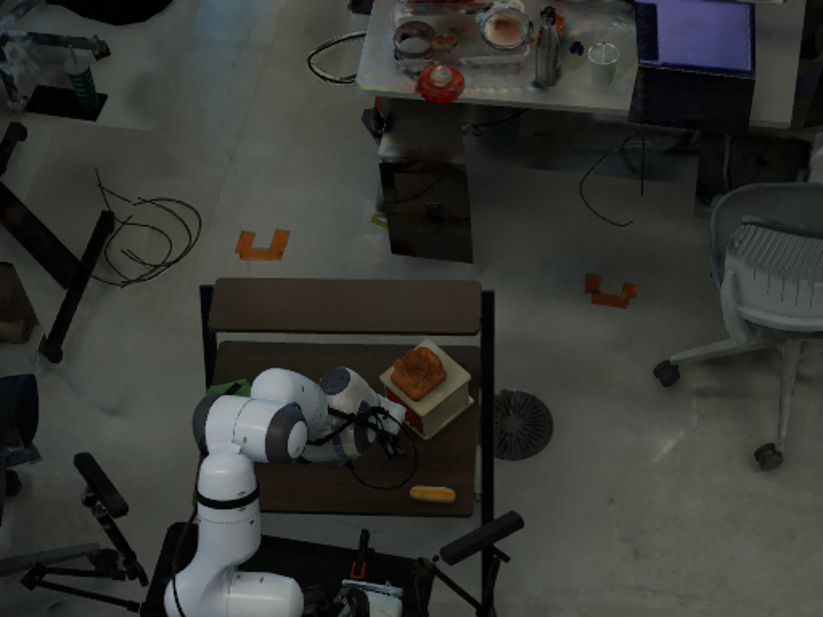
**Question:** What distance is the yellow toy bread from the camera at in feet? Just the number.
**Answer:** 11.3

**Question:** Does the width of the orange plush toy near (412,378) exceed 0.9 ft? Return a boolean.
**Answer:** False

**Question:** Depth of the light grey chair near (749,245) from the viewer in feet? Just the number.
**Answer:** 12.5

